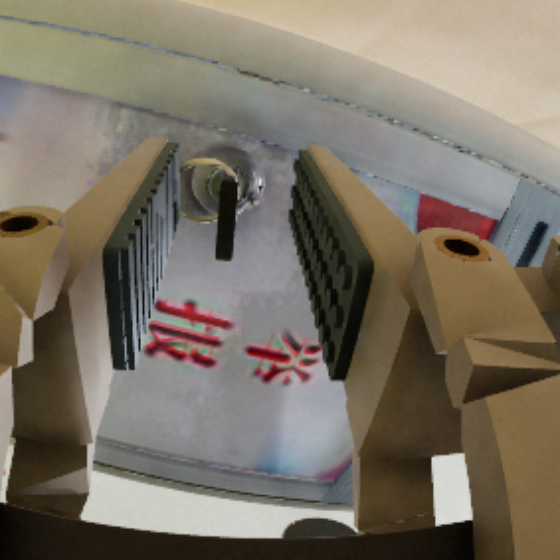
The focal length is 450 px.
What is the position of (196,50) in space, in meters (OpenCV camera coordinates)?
(-0.021, -0.062, 0.109)

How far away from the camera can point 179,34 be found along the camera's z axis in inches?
4.20

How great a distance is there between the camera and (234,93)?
117 mm

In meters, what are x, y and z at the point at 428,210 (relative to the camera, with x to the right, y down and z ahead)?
(0.050, -0.022, 0.145)

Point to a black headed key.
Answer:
[222, 242]

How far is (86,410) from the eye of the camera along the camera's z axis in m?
0.046

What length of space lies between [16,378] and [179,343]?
0.120 meters

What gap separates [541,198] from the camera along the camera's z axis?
145 millimetres

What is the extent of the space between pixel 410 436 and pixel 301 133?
0.097m

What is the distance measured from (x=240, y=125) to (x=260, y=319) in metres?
0.068

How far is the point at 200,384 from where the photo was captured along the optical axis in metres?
0.173

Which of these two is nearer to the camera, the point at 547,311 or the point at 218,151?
the point at 547,311

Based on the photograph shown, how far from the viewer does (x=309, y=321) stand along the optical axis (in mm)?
162

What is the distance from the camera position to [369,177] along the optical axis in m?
0.137

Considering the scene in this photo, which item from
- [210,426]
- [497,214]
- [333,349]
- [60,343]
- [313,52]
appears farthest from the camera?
[210,426]

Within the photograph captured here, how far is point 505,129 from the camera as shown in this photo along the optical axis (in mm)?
135

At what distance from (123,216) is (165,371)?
0.397ft

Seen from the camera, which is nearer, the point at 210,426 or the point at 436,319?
the point at 436,319
